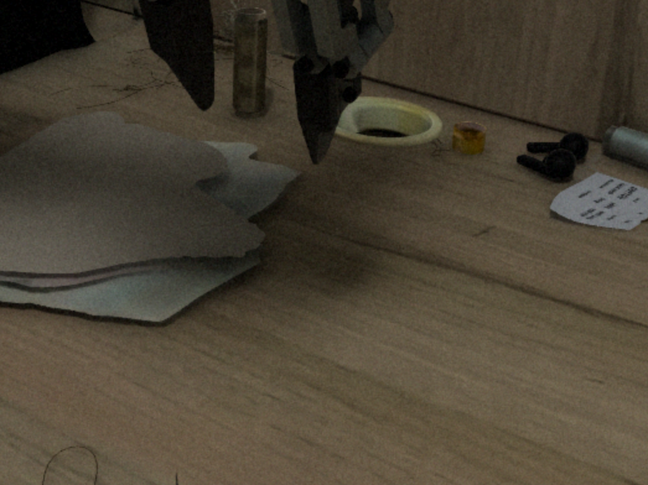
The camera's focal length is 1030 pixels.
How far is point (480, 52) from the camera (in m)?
0.628
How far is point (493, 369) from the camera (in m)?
0.380
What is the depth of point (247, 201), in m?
0.480
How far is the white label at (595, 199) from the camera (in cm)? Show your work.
True size ≈ 4.3 cm
Endpoints: (564, 189), (647, 217)
Size in pixels = sqrt((647 - 564)^2 + (217 - 189)^2) = 88 px
Distance from the camera = focal length * true size / size in pixels = 1030 * 4.3 / 88 = 50.3 cm
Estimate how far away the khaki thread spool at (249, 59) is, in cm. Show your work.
True size ≈ 6.3 cm
Endpoints: (248, 118), (251, 7)
Size in pixels = sqrt((251 - 248)^2 + (118 - 7)^2) = 111 px
Distance from the camera = focal length * true size / size in pixels = 1030 * 6.3 / 111 = 58.5 cm
